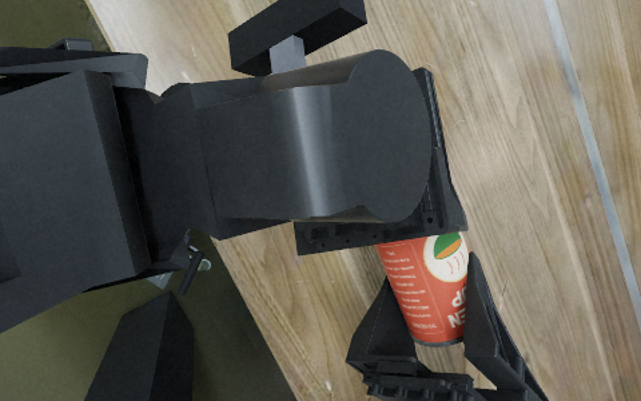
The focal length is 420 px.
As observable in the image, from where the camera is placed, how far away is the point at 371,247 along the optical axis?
1.506 feet

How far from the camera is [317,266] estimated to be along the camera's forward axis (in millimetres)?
446

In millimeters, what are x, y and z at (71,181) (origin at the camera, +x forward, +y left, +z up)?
(130, 71, 6)

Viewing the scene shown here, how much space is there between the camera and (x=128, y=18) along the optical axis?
37.2 cm

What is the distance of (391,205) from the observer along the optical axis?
137mm

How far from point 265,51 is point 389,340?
227mm

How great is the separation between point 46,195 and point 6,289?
0.085 ft

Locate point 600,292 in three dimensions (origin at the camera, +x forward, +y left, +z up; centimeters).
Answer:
(55.9, -39.6, -12.5)

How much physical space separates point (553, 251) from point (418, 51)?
31.5 cm

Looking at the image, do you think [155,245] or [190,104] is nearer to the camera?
[190,104]

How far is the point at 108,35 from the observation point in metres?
0.370

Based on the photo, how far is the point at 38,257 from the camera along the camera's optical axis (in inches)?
4.84

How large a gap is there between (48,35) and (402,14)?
1.039 meters

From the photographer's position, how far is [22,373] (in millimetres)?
1200

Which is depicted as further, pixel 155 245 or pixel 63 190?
pixel 155 245

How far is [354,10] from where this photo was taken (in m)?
0.226

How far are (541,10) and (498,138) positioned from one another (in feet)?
0.536

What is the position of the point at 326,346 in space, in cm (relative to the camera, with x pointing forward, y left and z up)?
(46.0, -1.2, -15.5)

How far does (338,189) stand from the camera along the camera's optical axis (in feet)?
0.382

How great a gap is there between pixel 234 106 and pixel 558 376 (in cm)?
62.1
